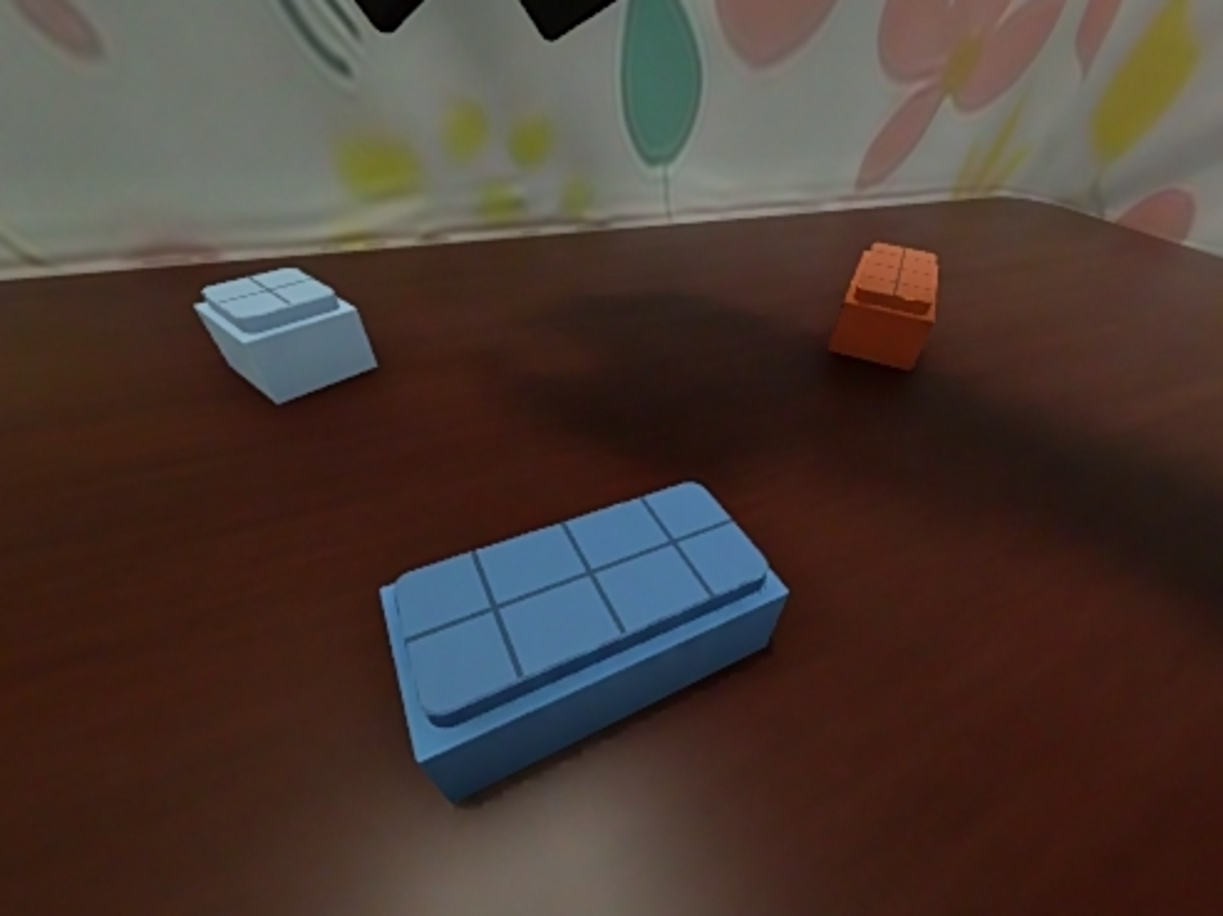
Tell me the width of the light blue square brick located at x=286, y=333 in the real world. About 3.9 cm
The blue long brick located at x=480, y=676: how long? About 6.1 cm
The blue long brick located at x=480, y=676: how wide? About 3.6 cm
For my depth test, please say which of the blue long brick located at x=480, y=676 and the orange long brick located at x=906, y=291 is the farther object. The orange long brick
